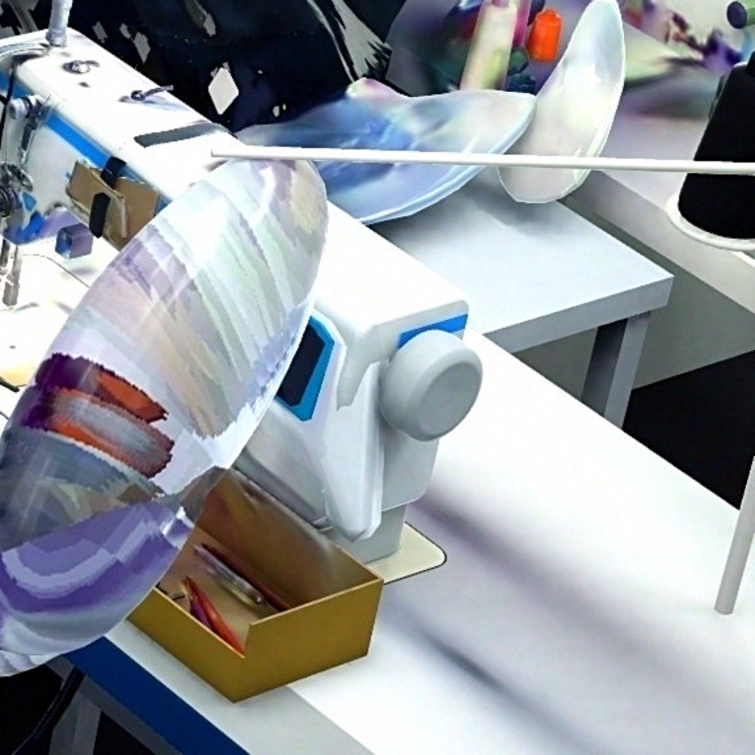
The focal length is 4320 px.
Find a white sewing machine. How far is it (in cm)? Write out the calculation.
Location: (421, 405)
Opposite edges: (399, 431), (461, 339)
Span in pixels = sqrt((461 - 399)**2 + (431 - 339)**2) = 111 px
True span ~ 7.3 cm
Depth = focal length * true span / span in pixels = 4320 * 7.3 / 111 = 284.1 cm
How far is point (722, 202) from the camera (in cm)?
289.1
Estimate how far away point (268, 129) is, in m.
3.525
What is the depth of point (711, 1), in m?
3.769
